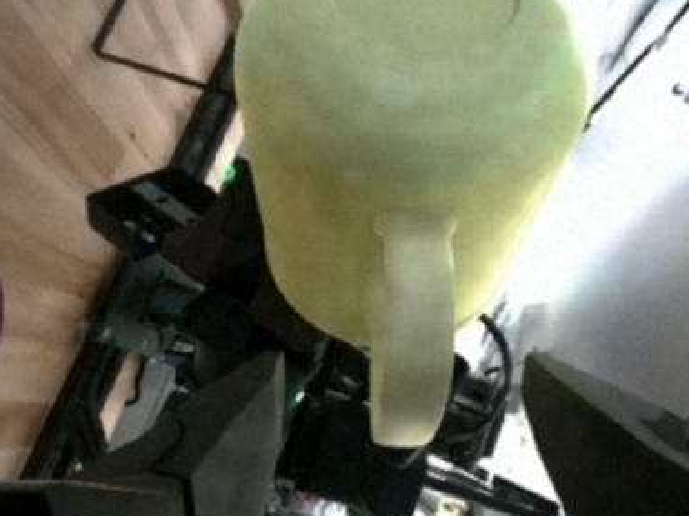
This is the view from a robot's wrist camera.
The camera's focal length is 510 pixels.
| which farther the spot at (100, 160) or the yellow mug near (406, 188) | spot at (100, 160) |
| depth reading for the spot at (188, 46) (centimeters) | 55.9 |
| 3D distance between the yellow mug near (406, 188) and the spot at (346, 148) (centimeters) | 1.3 |
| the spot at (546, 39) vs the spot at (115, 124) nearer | spot at (546, 39) |
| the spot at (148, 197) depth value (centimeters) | 24.1 |
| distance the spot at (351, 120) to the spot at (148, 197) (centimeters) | 17.7 |
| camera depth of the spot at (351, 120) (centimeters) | 9.1 |
